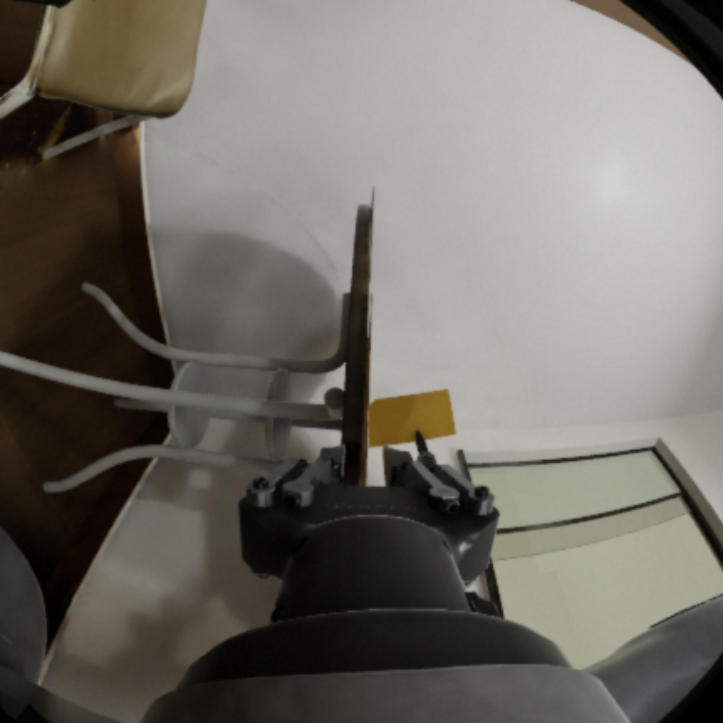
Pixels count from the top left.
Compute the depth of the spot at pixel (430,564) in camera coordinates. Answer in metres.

Approximately 0.067 m

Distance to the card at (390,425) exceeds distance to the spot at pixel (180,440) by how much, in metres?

Approximately 0.180 m

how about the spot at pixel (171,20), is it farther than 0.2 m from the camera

Yes

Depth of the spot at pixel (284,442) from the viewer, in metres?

Approximately 0.660 m

